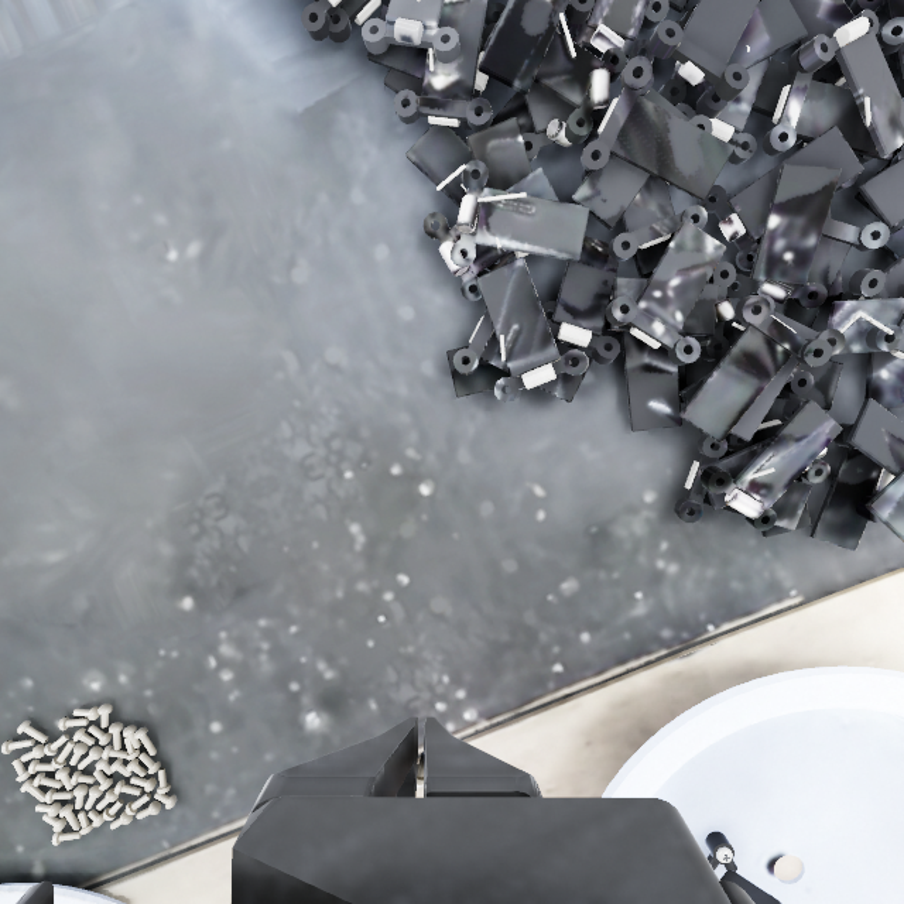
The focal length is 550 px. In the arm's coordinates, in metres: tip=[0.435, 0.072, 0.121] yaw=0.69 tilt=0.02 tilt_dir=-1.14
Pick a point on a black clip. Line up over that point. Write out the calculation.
Black clip: at (480, 205)
Spot straight below the gripper: (428, 674)
Offset right in the image: about 0.018 m
Offset up in the image: about 0.163 m
Image right, in the arm's axes = (cos(yaw), sin(yaw)) = (cos(0.69), sin(0.69)) = (0.771, 0.637)
Image up, in the arm's axes = (-sin(yaw), cos(yaw)) = (-0.637, 0.771)
Move = offset right * image right + offset up * image up = 0.018 * (0.771, 0.637) + 0.163 * (-0.637, 0.771) = (-0.090, 0.137) m
New position = tip + move = (0.435, 0.072) + (-0.090, 0.137) = (0.345, 0.209) m
Length of the move = sqrt((-0.090)^2 + 0.137^2) = 0.164 m
Already lined up (within 0.02 m)? 0.164 >= 0.02, so no
